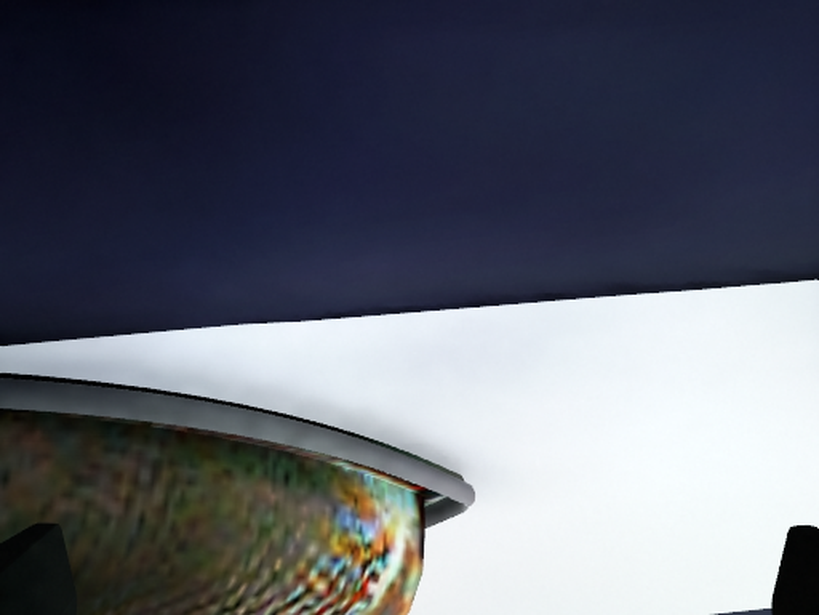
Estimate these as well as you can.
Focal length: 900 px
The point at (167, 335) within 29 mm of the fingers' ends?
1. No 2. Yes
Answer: 1
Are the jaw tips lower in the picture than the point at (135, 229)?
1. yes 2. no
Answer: 1
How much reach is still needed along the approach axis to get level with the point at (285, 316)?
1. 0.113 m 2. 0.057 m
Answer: 2
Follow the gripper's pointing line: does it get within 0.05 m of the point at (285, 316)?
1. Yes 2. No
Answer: 1
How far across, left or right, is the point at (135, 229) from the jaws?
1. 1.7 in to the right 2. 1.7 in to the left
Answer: 2
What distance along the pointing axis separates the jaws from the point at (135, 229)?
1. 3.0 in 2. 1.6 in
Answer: 2
